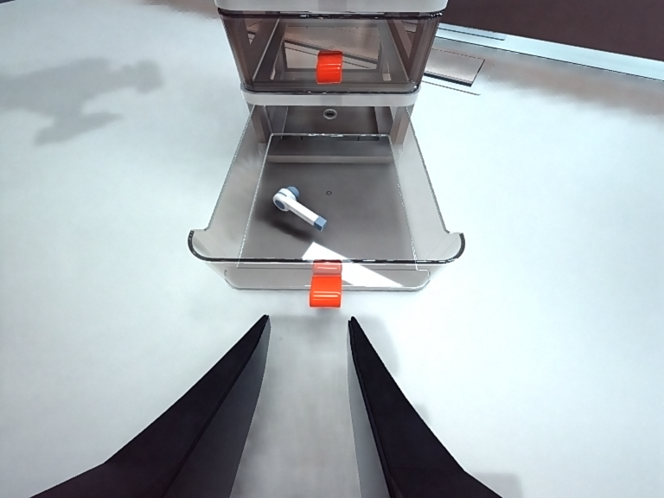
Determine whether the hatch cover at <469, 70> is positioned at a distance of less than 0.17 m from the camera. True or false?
false
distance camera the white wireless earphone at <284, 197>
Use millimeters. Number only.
157
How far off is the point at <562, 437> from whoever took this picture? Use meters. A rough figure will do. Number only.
0.11
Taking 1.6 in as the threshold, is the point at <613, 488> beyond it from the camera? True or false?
true
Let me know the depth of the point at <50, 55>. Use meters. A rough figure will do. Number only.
0.33
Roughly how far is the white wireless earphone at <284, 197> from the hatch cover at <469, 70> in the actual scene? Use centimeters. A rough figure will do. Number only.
33
